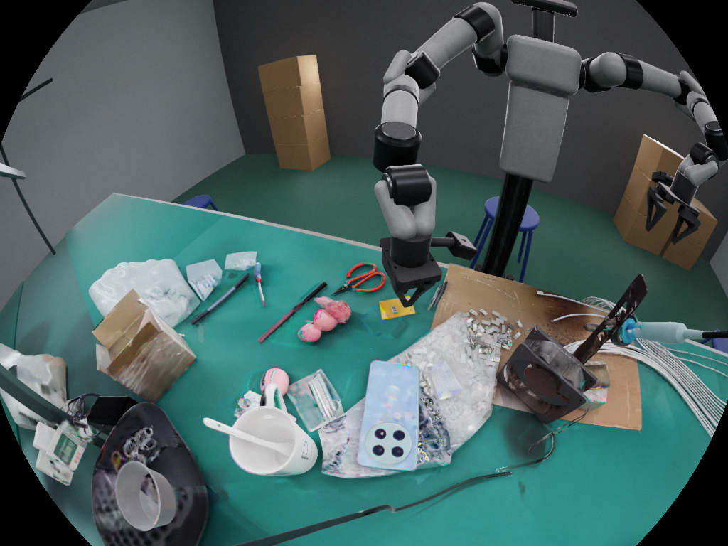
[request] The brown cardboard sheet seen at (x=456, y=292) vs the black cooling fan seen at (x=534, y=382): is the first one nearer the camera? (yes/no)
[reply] no
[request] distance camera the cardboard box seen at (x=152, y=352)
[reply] It's about 33.8 centimeters away.
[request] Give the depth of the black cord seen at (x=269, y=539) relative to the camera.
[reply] Somewhere near 6.6 centimeters.
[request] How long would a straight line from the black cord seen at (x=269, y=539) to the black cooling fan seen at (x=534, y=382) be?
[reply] Best guess: 35.4 centimeters.
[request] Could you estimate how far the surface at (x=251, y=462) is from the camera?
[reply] Its depth is about 22.9 centimeters.
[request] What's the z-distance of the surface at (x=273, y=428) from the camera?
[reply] Somewhere near 28.2 centimeters.
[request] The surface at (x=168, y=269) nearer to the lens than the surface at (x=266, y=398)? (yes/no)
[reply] no
